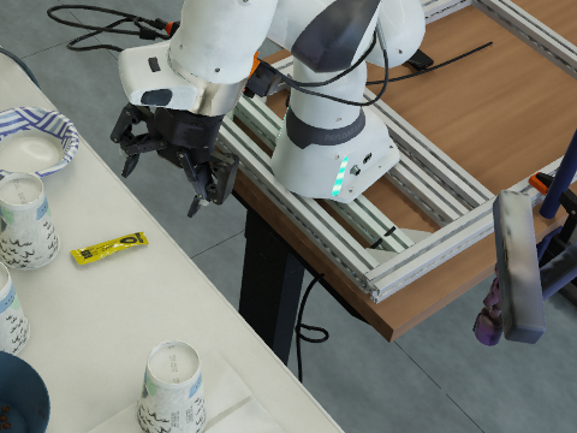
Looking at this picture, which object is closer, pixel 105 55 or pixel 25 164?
pixel 25 164

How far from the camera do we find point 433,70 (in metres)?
1.89

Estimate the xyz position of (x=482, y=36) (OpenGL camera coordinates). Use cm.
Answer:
(39.4, 36.5, -198.0)

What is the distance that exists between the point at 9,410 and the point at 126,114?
38.6cm

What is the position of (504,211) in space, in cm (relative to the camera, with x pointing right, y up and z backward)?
(23.0, 0.6, -104.2)

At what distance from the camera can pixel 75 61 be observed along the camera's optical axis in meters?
2.91

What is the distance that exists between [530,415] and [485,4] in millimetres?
943

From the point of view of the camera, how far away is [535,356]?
93.50 inches

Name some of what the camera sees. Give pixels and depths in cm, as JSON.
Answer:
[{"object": "purple patterned paper dish", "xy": [52, 136], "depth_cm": 146.7}, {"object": "yellow packet", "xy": [109, 245], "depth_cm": 133.6}]

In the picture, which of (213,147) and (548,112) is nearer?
(213,147)

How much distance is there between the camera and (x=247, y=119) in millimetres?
1721

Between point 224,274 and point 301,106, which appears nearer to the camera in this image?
point 301,106

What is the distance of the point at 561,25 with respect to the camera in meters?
2.03

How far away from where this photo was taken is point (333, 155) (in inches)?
59.77

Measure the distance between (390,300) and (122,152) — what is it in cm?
55.3

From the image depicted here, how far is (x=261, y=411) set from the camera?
1.20 meters

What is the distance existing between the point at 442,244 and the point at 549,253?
253 millimetres

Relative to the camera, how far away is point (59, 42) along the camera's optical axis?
296.3cm
